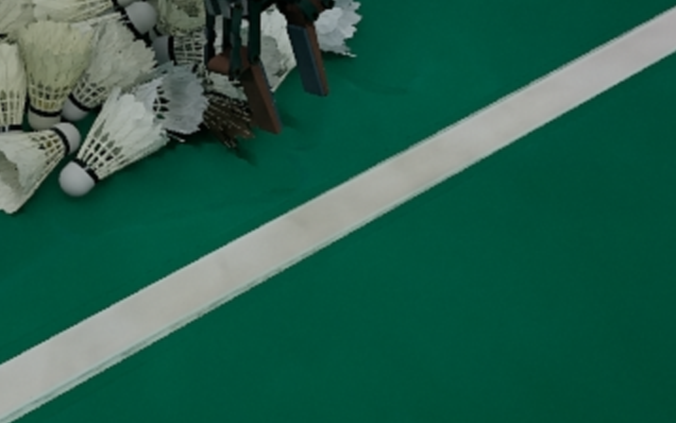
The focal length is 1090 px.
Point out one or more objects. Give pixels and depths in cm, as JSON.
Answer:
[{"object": "cream shuttlecock", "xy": [61, 76], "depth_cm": 83.6}]

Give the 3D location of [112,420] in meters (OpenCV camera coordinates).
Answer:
(-0.147, 0.136, 0.712)

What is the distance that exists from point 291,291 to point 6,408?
211 mm

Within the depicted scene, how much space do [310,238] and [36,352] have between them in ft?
0.705

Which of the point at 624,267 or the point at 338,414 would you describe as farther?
the point at 624,267

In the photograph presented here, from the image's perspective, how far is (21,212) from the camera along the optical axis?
0.824m

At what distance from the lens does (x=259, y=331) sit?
2.508 feet

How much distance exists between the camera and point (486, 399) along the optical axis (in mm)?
739

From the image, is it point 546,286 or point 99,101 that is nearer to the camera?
point 546,286

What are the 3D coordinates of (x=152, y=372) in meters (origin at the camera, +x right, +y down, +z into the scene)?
(-0.125, 0.109, 0.737)

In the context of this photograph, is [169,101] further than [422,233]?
Yes

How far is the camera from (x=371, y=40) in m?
0.978

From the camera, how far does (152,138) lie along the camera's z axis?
841 mm

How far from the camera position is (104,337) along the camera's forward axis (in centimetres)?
75.4

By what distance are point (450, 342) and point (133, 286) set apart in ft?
0.751

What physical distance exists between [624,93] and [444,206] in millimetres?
214

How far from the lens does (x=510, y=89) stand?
0.944m

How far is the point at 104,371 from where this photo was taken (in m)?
0.736
